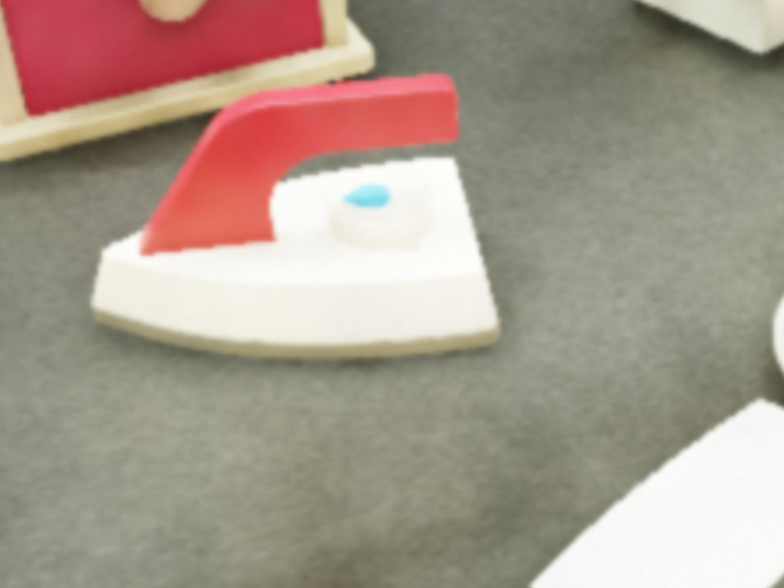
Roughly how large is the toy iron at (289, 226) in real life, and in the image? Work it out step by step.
True span ≈ 11.3 cm
Edge pixels: (115, 242), (468, 210)
Span in pixels = sqrt((468 - 115)^2 + (242 - 210)^2) = 354 px
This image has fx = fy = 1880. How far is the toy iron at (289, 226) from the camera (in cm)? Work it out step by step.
Depth = focal length * true span / span in pixels = 1880 * 11.3 / 354 = 60.0 cm
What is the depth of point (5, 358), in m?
0.599
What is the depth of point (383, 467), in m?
0.564
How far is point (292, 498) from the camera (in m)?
0.553
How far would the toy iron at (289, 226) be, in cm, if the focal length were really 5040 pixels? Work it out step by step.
Depth = focal length * true span / span in pixels = 5040 * 11.3 / 354 = 160.9 cm
